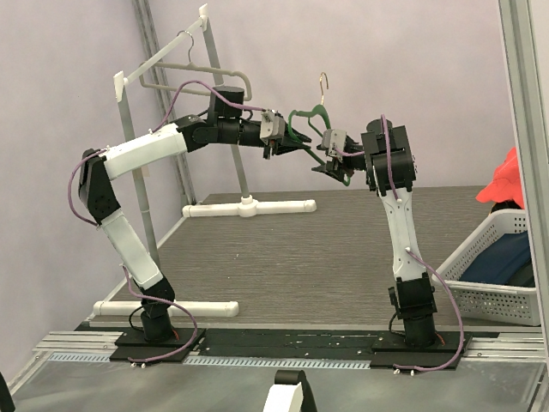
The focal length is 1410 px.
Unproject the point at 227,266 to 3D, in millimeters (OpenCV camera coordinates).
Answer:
(-114, 148, 3449)

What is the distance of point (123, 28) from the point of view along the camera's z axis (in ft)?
12.000

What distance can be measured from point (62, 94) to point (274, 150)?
0.623 metres

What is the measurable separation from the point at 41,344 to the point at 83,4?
84.8 centimetres

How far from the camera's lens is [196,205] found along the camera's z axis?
12.771 feet

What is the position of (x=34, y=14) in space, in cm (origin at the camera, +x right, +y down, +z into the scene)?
(-55.8, -44.6, 328.9)

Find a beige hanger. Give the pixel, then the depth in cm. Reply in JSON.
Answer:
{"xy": [196, 68], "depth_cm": 340.8}

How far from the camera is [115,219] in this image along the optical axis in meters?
2.991

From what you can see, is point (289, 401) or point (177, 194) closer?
point (289, 401)

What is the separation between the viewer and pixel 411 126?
3589 millimetres

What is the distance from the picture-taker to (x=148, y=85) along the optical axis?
3.532 metres

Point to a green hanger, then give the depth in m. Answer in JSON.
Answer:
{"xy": [323, 115], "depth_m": 3.246}

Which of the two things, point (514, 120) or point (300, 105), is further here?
point (300, 105)

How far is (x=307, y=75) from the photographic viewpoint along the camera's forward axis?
363.3cm

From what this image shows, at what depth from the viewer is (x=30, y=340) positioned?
3244 mm

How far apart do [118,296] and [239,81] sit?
0.684 m

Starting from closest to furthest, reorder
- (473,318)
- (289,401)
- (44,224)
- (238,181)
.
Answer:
(289,401), (473,318), (44,224), (238,181)

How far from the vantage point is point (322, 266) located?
3344mm

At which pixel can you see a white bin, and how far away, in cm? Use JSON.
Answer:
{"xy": [506, 221], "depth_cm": 317.0}

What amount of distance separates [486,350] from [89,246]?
3.639 ft
